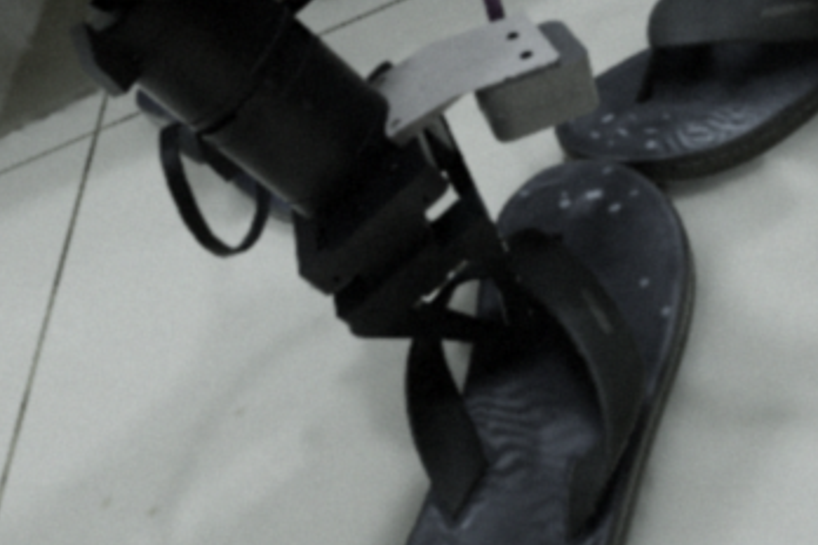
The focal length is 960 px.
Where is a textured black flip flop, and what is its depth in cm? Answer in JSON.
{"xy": [546, 482], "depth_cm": 36.7}
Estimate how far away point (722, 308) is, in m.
0.407
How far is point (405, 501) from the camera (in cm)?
40.5
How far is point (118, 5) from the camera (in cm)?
32.0
